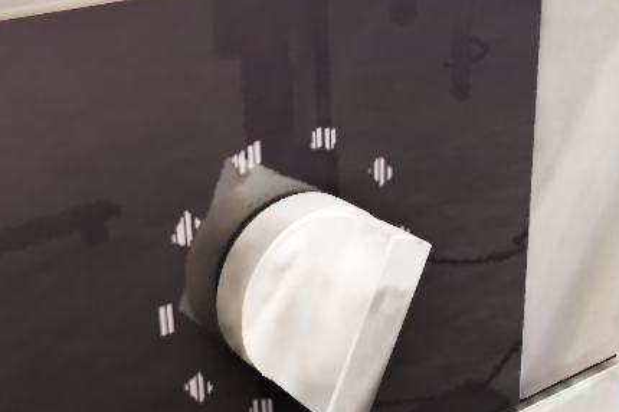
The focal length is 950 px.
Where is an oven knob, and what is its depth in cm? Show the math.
Pixel: (351, 270)
Edges: (278, 384), (346, 202)
Size in the image = √((346 − 278)² + (384 − 202)²) = 194 px
Real size ≈ 3.7 cm
Distance from the camera = focal length × real size / size in the image = 950 × 3.7 / 194 = 18.1 cm
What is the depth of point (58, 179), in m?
0.160
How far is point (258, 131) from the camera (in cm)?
17.8
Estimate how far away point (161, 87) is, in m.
0.165
